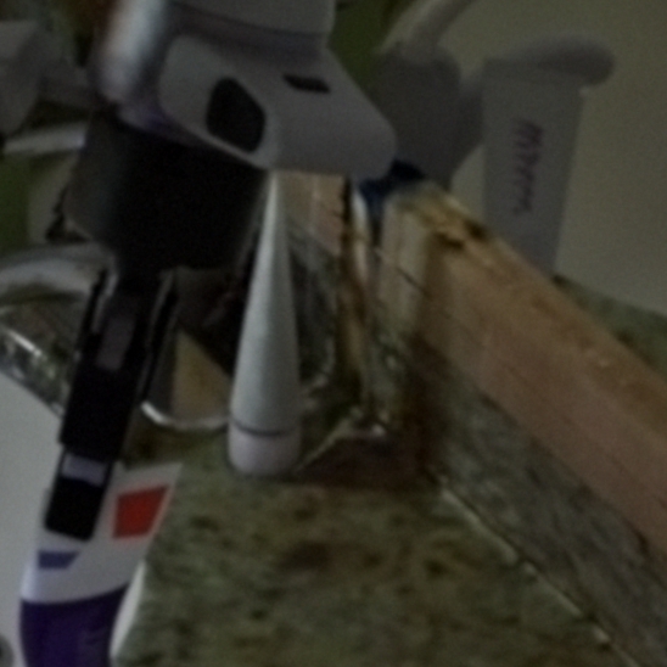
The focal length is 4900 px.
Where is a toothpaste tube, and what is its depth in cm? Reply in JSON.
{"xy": [59, 590], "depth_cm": 200.0}
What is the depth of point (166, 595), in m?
2.337
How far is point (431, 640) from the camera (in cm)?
232.0
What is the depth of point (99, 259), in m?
2.403
